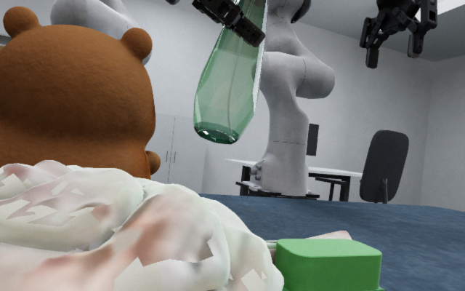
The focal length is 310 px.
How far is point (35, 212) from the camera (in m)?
0.071
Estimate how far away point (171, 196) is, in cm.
8.9
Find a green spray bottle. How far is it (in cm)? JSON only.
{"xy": [222, 81], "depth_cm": 42.2}
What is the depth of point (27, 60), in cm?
18.3
